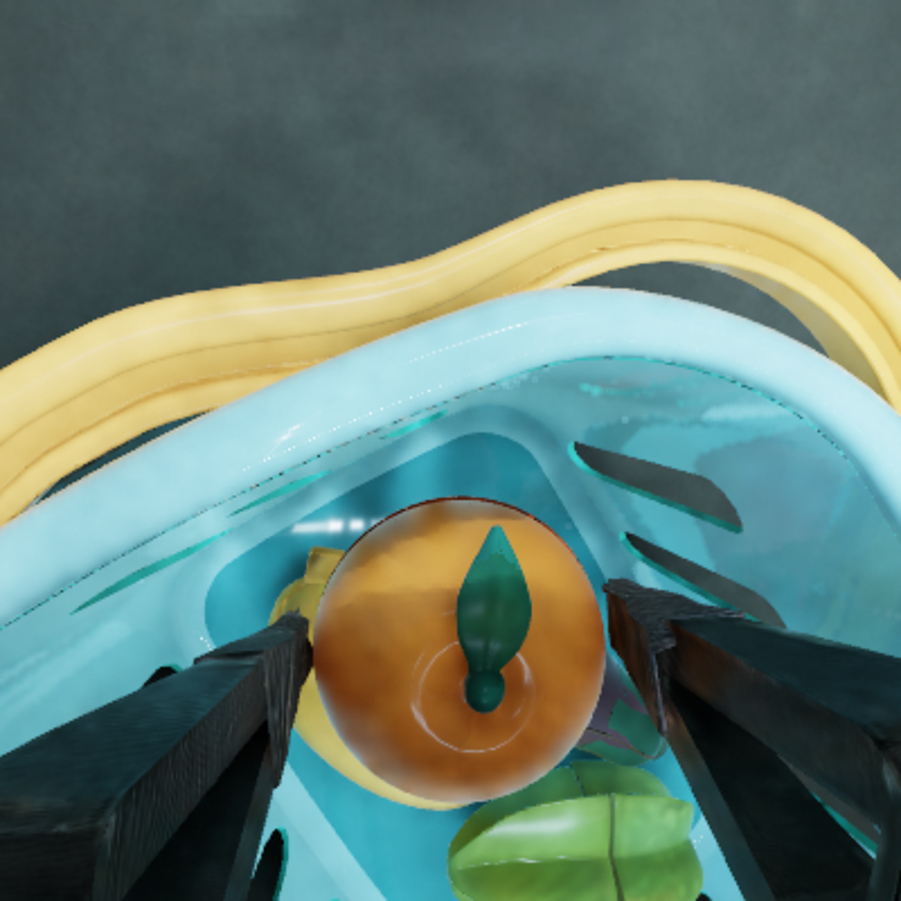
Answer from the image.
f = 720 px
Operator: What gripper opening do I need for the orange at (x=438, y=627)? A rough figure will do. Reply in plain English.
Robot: The span of the orange at (x=438, y=627) from edge to edge is 2 in.
